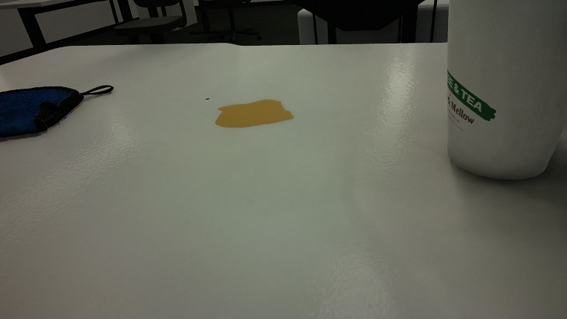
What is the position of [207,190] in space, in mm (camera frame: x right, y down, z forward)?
(-51, 21, 247)

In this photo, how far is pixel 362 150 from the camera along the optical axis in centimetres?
27.3

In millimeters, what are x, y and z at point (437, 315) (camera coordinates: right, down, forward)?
(63, 63, 150)

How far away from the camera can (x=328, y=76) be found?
17.06 inches

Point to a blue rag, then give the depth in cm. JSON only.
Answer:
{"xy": [38, 107], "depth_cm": 38.2}

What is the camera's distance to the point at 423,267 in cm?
17.2

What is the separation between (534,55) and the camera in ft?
0.59

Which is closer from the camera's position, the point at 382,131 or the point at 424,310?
the point at 424,310

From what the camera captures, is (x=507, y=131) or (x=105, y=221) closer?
(x=507, y=131)

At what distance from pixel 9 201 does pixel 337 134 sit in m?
0.24

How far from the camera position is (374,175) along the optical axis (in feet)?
0.80

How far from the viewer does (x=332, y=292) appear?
16.4 cm

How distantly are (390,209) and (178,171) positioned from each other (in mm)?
153

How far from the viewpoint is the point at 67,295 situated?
17.9cm

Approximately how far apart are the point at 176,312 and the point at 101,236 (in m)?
0.08

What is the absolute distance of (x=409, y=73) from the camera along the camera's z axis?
0.41 metres

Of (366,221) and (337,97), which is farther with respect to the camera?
(337,97)

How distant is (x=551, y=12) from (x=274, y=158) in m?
0.18
